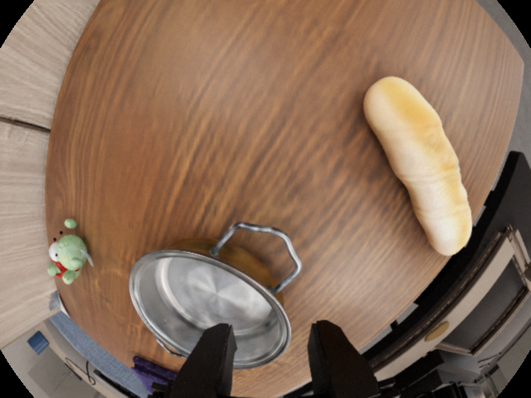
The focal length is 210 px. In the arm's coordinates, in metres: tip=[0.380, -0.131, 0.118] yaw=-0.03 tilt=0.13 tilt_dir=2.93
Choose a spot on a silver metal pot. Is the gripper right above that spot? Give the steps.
Silver metal pot: pixel (198, 296)
Where the gripper would land: (276, 298)
Error right in the picture: about -0.055 m
Error up in the picture: about -0.009 m
Picture right, in the arm's axes = (cos(yaw), sin(yaw)) = (cos(-0.03), sin(-0.03)) = (1.000, -0.030)
Picture up, in the arm's axes = (-sin(yaw), cos(yaw)) = (0.030, 1.000)
Move = error right * picture right + error up * picture up = -0.055 * (1.000, -0.030) + (-0.009) * (0.030, 1.000) = (-0.055, -0.007) m
Goal = tip + move = (0.380, -0.131) + (-0.055, -0.007) = (0.325, -0.138) m
Distance to move = sqrt((-0.055)^2 + (-0.007)^2) = 0.055 m
Lined up (within 0.02 m)? 0.055 >= 0.02, so no
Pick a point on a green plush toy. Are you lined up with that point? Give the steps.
Green plush toy: pixel (64, 263)
Where the gripper would land: (276, 298)
Error right in the picture: about -0.177 m
Error up in the picture: about 0.009 m
Picture right, in the arm's axes = (cos(yaw), sin(yaw)) = (cos(-0.03), sin(-0.03)) = (1.000, -0.030)
Picture up, in the arm's axes = (-sin(yaw), cos(yaw)) = (0.030, 1.000)
Move = error right * picture right + error up * picture up = -0.177 * (1.000, -0.030) + 0.009 * (0.030, 1.000) = (-0.177, 0.014) m
Goal = tip + move = (0.380, -0.131) + (-0.177, 0.014) = (0.203, -0.117) m
Distance to move = sqrt((-0.177)^2 + 0.014^2) = 0.178 m
Lined up (within 0.02 m)? 0.178 >= 0.02, so no
